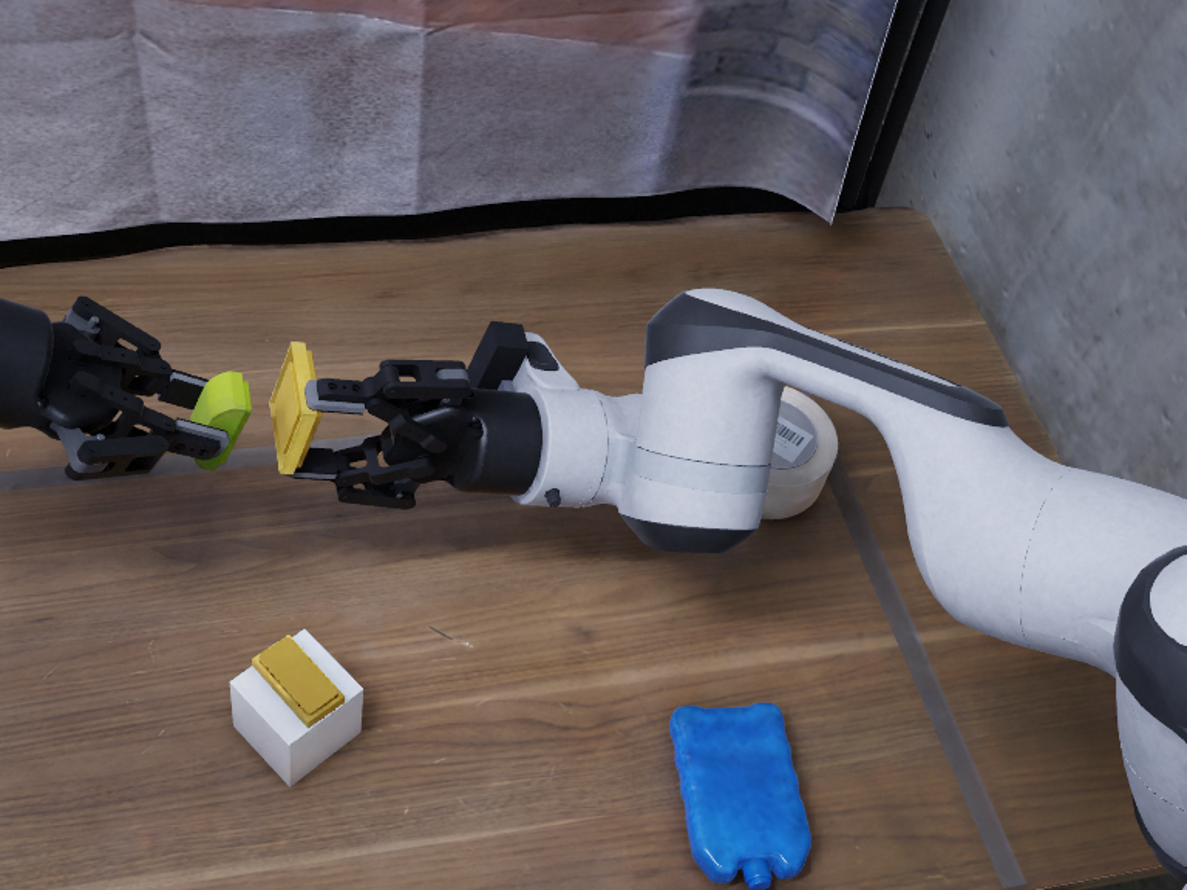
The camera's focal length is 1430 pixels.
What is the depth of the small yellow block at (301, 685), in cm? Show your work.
Real span ≈ 6.4 cm
Edges: (268, 647), (327, 713)
Span in the image = √((327 − 268)² + (713 − 647)²) = 89 px
Depth = focal length × real span / span in the image = 1430 × 6.4 / 89 = 102.8 cm
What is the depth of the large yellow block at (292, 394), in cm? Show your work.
Real span ≈ 7.9 cm
Edges: (287, 350), (302, 465)
Span in the image = √((302 − 287)² + (465 − 350)²) = 116 px
Depth = focal length × real span / span in the image = 1430 × 7.9 / 116 = 97.4 cm
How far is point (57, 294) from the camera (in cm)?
128.0
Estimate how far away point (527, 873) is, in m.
1.011
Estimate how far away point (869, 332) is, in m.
1.410
